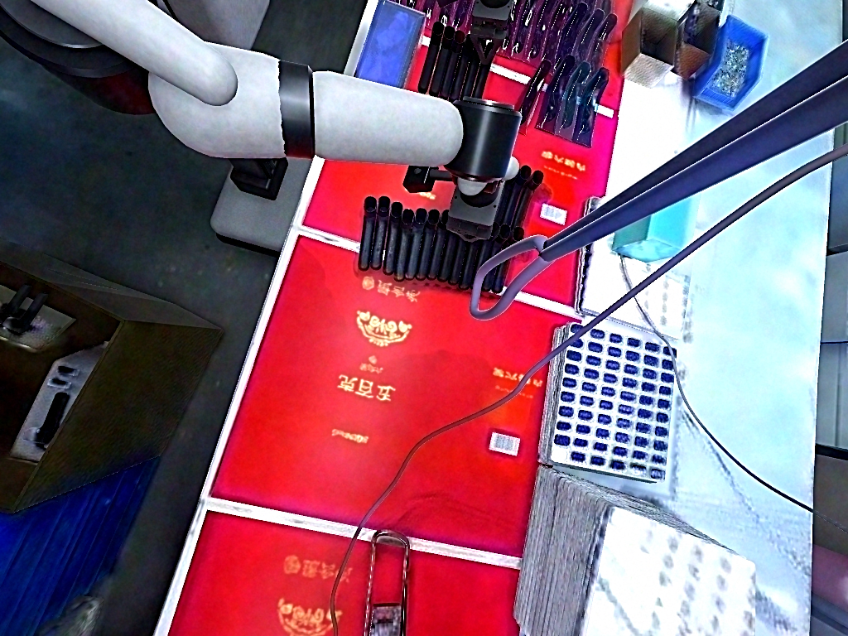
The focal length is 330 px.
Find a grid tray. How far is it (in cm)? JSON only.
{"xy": [596, 383], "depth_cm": 63.5}
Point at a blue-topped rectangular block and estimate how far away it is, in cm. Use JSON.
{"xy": [392, 70], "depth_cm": 64.2}
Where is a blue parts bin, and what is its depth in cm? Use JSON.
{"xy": [735, 25], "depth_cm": 78.9}
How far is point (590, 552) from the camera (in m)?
0.48
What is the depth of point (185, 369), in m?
1.11
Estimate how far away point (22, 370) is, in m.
1.00
